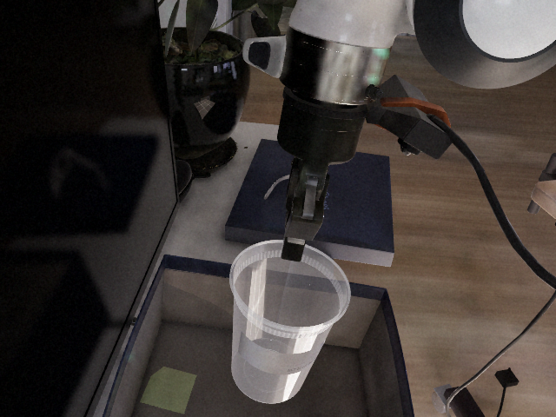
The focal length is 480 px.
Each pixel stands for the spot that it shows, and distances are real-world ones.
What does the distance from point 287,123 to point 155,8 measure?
1.036 feet

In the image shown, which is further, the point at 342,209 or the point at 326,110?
the point at 342,209

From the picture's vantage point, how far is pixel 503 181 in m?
2.197

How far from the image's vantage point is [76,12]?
0.406 m

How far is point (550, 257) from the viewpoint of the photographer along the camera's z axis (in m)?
1.772

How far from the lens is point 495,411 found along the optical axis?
124.6cm

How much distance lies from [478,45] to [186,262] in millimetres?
389

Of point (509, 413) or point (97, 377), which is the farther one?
point (509, 413)

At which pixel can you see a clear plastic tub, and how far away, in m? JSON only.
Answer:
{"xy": [274, 357], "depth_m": 0.446}

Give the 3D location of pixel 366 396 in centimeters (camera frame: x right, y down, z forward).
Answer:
(10.6, 22.5, 57.1)

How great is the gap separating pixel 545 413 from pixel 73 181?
1334 millimetres

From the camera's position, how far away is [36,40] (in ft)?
1.143

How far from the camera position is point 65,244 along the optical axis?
1.356ft

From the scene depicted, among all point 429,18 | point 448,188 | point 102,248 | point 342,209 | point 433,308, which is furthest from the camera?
point 448,188

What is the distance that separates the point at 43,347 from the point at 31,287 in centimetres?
5.7

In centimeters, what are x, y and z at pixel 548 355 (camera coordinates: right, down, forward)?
(79.7, 43.4, 140.4)

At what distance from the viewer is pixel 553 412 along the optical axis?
4.117 ft

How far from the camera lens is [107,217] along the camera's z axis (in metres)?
0.501
